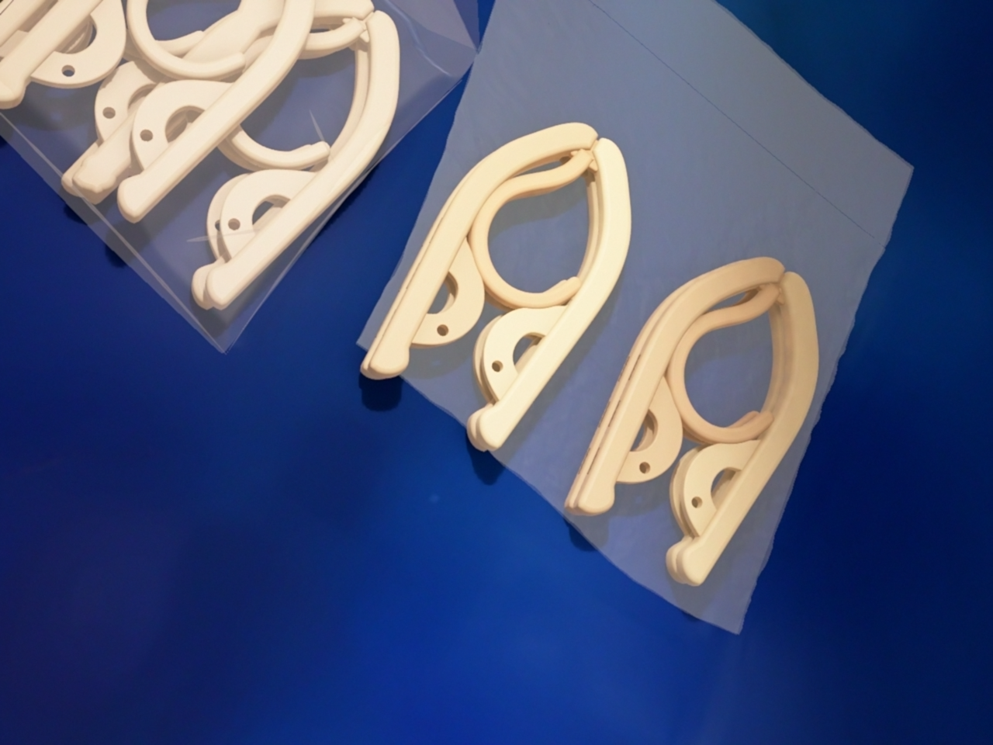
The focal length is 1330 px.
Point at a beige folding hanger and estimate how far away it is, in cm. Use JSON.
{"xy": [432, 272], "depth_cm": 48.4}
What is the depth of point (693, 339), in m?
0.509
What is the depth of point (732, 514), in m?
0.497
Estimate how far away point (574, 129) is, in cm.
51.1
